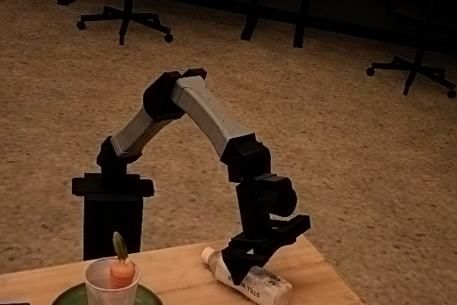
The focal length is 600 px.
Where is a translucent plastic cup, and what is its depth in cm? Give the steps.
Pixel: (104, 300)
Edge pixels: (87, 293), (133, 303)
Size in pixels = sqrt((133 - 87)^2 + (303 - 293)^2) = 47 px
Physical size ≈ 8.1 cm
Distance from the camera = focal length * physical size / size in pixels = 600 * 8.1 / 47 = 103.4 cm
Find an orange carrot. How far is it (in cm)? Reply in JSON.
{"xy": [119, 267], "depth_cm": 102.7}
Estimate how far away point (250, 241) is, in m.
1.171
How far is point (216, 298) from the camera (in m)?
1.230
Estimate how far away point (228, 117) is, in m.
1.171
